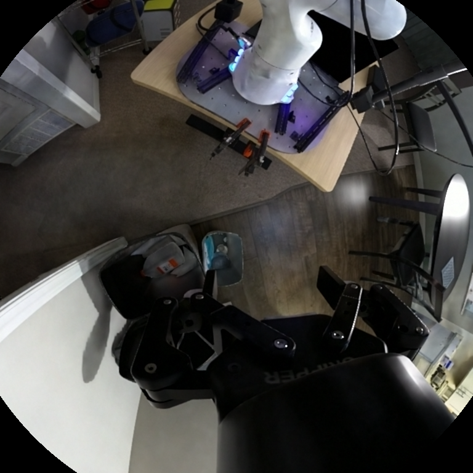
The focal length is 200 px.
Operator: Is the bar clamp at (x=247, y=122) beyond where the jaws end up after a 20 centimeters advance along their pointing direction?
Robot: yes
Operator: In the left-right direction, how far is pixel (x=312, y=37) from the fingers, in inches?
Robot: 3.9 inches right
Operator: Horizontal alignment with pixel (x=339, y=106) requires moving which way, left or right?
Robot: right
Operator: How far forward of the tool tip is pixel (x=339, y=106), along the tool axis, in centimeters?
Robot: approximately 17.2 centimeters
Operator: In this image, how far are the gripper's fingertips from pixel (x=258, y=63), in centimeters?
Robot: approximately 38.5 centimeters
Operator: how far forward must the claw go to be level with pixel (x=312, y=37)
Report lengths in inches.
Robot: approximately 4.0 inches
